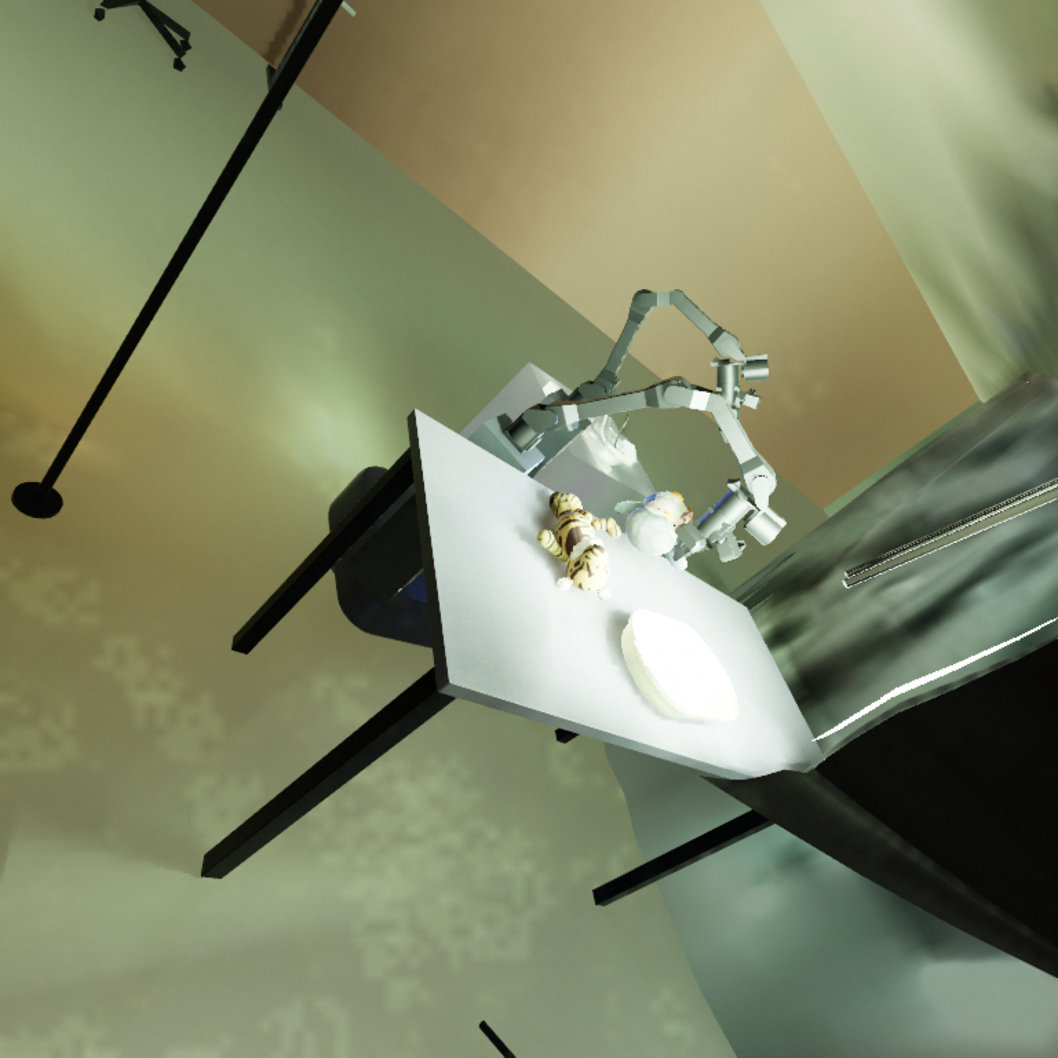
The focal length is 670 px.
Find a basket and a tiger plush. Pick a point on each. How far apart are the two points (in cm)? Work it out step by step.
Basket: at (664, 660), depth ~ 133.2 cm
Tiger plush: at (571, 521), depth ~ 127.1 cm
Offset across the image ~ 33.5 cm
Depth offset = 133.2 - 127.1 = 6.1 cm
Distance = sqrt(offset across the image**2 + depth offset**2) = sqrt(33.5**2 + 6.1**2) = 34.1 cm
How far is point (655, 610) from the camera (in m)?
1.464
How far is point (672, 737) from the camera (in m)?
1.171
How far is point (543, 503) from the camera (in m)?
1.398
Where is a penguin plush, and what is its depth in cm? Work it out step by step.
Position in the image: (648, 520)
Edges: (647, 496), (680, 570)
Size in the image = sqrt((680 - 647)**2 + (570 - 496)**2) = 81 px
Real size ~ 18.2 cm
Distance = focal length * real size / size in the image = 670 * 18.2 / 81 = 150.5 cm
